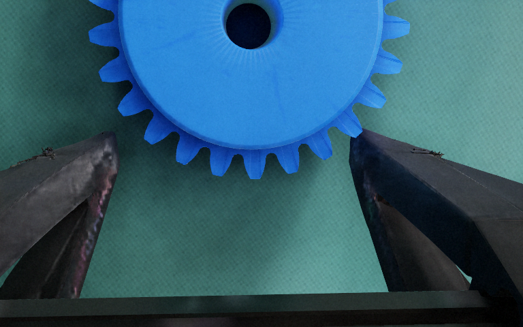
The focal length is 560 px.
Input: Relative to my gripper, is the spot at pixel (x=176, y=144) on the left or the right? Use a full sentence.
Output: Relative to my fingers, the spot at pixel (x=176, y=144) is on my left.
Input: How far away is the spot at pixel (x=478, y=135) from the hand's fingertips? Use a full sentence.
Output: The gap from the gripper tips to the spot at pixel (x=478, y=135) is around 7.9 cm.
Input: What's the fingertip-to-target distance if the target is the spot at pixel (x=257, y=37)? Use a full sentence.
Output: The spot at pixel (x=257, y=37) lies roughly 3.3 cm from the fingertips.
Input: how far is the spot at pixel (x=176, y=144) in front of gripper along the direction its pointing
Use a full sentence.
Output: The fingertips would draw level with the spot at pixel (x=176, y=144) after a forward move of 1.1 cm.
